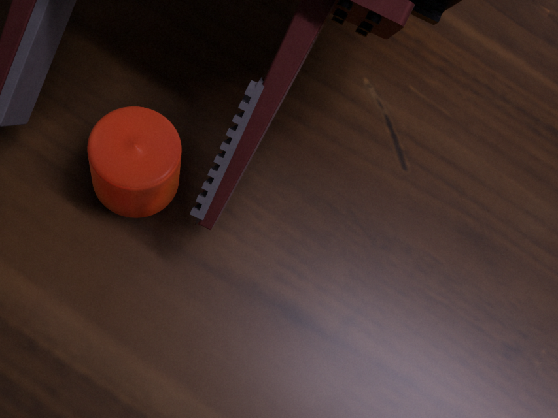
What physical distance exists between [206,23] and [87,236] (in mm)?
89

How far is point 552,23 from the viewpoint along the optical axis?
268mm

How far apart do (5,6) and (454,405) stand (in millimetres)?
198

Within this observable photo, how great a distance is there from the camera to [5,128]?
21.0cm

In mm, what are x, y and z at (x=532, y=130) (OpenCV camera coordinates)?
(96, -30, 248)

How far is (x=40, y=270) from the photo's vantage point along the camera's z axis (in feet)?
0.647

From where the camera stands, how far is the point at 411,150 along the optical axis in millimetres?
235

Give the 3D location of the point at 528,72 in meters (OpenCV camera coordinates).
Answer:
(0.098, -0.054, 0.257)

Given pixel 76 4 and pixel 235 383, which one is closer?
pixel 235 383

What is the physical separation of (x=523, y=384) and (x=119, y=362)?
0.421 feet

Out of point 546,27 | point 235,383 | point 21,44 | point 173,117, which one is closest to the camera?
point 21,44

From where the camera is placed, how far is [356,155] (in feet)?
0.756

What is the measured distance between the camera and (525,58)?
0.849 ft

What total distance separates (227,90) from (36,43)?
7.0cm

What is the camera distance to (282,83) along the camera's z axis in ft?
0.572

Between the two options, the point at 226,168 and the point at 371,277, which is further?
the point at 371,277

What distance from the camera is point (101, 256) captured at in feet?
0.663
